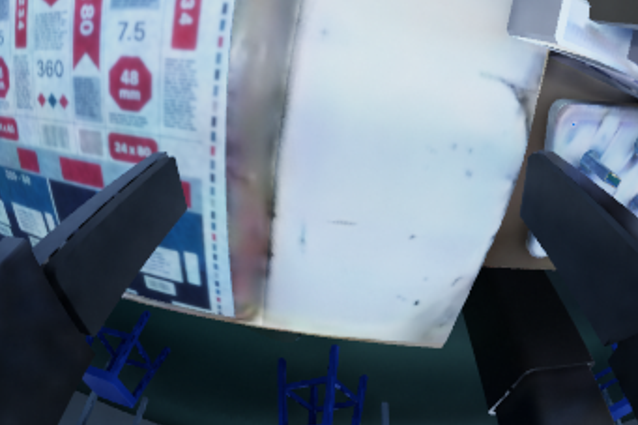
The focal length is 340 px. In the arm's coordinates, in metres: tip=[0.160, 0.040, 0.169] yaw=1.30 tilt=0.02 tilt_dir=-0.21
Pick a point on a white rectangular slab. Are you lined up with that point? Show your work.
White rectangular slab: at (427, 8)
Where the gripper would land: (357, 74)
Error right in the picture ≈ 0.043 m
Error up in the picture ≈ 0.043 m
Picture right, in the arm's axes = (cos(yaw), sin(yaw)) = (cos(1.30), sin(1.30)) = (0.267, 0.964)
Picture up, in the arm's axes = (-sin(yaw), cos(yaw)) = (-0.964, 0.267)
Move = error right * picture right + error up * picture up = 0.043 * (0.267, 0.964) + 0.043 * (-0.964, 0.267) = (-0.030, 0.053) m
Goal = tip + move = (0.160, 0.040) + (-0.030, 0.053) = (0.130, 0.093) m
Length of the move = sqrt((-0.030)^2 + 0.053^2) = 0.061 m
Lined up (within 0.02 m)? 0.061 >= 0.02, so no
